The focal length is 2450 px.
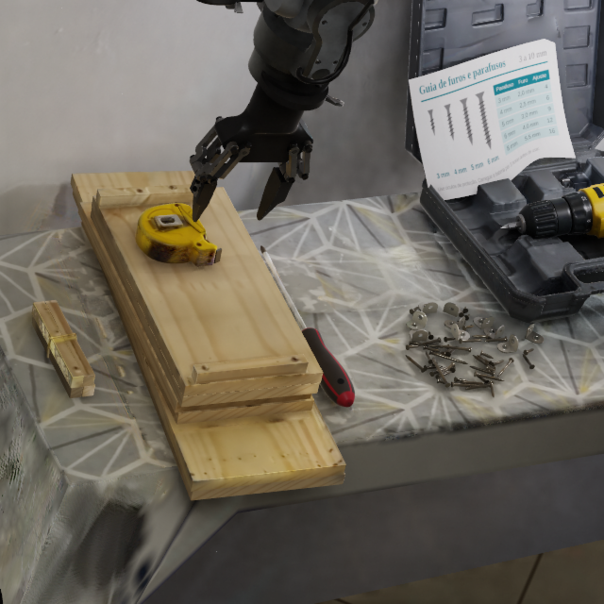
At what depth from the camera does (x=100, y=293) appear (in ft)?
7.905

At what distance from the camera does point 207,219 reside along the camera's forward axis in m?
2.410

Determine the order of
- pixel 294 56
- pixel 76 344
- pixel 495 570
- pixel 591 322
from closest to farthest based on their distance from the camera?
1. pixel 294 56
2. pixel 76 344
3. pixel 591 322
4. pixel 495 570

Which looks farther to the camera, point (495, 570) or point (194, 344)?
point (495, 570)

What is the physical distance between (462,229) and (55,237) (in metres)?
0.424

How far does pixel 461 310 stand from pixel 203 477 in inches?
16.96

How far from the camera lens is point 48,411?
225.5 cm

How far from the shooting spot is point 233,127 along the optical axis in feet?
7.302

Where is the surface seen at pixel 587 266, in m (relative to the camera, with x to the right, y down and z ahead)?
(0.296, -0.037, 2.539)

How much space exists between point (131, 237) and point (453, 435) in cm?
36.4

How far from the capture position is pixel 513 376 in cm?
243.0

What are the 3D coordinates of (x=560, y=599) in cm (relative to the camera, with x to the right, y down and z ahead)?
(34.7, 40.1, 329.5)

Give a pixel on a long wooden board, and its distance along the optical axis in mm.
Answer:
(197,448), 2213 mm

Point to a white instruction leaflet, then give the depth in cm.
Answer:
(511, 88), 265.9 cm

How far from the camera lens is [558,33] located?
8.805 feet

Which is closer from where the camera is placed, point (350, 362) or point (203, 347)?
point (203, 347)

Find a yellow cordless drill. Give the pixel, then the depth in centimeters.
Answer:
(542, 214), 257.0 centimeters

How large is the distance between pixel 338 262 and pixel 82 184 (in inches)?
10.81

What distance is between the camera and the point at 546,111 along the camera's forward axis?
105.77 inches

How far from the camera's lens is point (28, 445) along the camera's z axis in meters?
2.242

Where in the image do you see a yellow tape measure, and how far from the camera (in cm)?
[154,234], 233.2 cm
